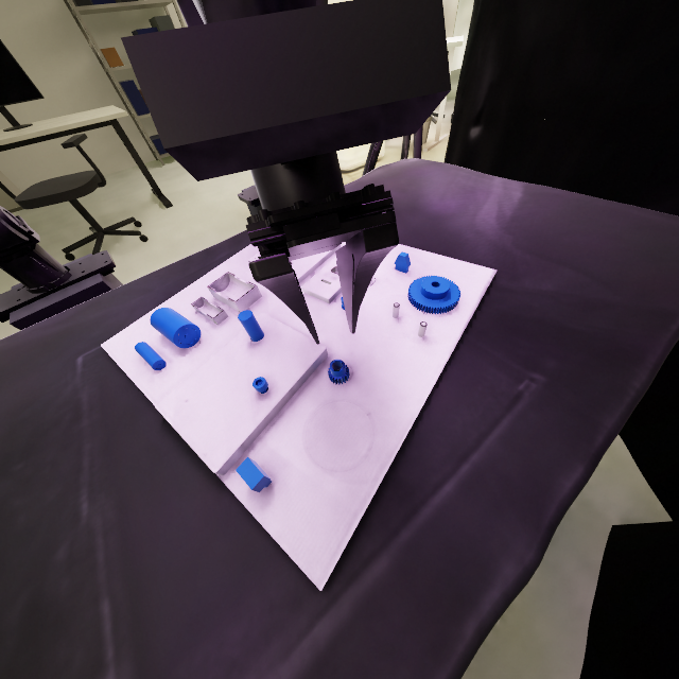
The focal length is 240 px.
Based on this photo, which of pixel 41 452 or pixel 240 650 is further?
pixel 41 452

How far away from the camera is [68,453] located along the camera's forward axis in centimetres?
24.6

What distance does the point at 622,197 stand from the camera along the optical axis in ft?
2.33

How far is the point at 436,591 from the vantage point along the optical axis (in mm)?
157

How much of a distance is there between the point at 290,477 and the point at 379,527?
0.08 meters

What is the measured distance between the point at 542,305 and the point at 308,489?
1.084 feet

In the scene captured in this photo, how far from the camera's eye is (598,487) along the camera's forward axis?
2.526 feet

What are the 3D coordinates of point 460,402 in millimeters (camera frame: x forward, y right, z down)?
(234, 116, 60)

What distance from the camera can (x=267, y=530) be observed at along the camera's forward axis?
18.4cm

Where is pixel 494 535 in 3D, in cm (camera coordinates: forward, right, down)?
(16.8, 10.6, 13.4)

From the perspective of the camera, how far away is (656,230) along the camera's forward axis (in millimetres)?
354

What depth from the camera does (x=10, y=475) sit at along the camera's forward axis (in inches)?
9.40

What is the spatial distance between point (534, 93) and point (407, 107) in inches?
54.39

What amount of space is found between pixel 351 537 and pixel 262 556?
6.7cm

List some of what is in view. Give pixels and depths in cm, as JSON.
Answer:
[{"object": "large blue cylinder", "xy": [164, 320], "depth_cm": 29.4}, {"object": "large blue round gear", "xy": [431, 300], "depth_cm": 29.6}, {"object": "thin blue rod", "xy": [151, 357], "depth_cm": 28.5}, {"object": "blue peg", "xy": [251, 330], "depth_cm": 26.9}]

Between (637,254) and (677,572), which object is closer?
(637,254)

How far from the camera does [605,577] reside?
2.086 feet

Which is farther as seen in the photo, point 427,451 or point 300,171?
point 427,451
